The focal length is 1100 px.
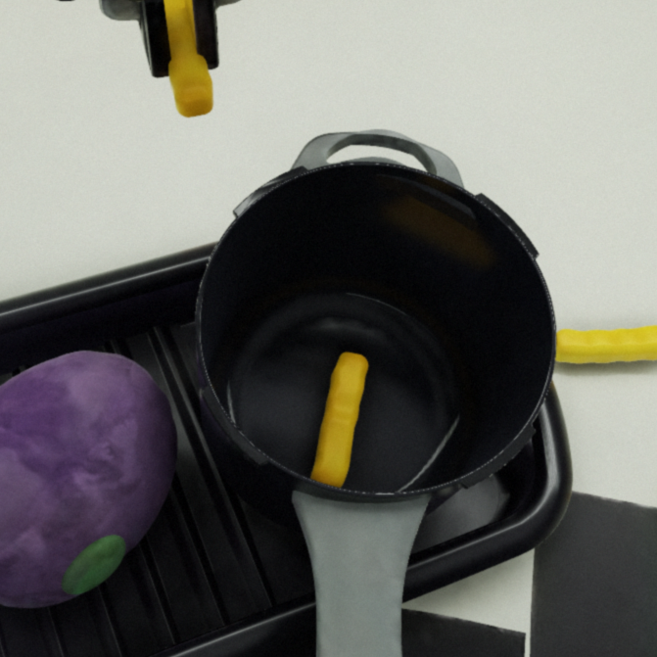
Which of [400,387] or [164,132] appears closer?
[400,387]

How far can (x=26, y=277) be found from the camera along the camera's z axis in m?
0.44

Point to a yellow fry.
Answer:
(331,428)

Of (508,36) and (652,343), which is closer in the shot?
(652,343)

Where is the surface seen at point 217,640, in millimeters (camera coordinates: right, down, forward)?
(-35, 98, 345)

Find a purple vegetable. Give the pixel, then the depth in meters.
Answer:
(94,434), 0.336 meters

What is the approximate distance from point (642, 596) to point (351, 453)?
120mm

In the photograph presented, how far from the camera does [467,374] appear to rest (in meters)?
0.42

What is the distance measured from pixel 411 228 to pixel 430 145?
115 millimetres

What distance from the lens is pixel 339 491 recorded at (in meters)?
0.32

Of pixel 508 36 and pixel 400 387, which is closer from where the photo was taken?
pixel 400 387

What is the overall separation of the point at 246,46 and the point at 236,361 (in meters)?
0.17

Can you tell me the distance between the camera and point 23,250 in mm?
443

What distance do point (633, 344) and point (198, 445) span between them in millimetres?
180

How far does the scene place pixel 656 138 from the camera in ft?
1.71

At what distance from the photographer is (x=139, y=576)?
380 millimetres

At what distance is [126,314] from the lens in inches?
16.34

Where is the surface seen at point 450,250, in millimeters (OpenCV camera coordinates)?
(44, -28, 394)

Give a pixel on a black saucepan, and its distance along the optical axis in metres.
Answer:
(267, 303), 0.425 metres

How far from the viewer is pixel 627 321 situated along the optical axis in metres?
0.47
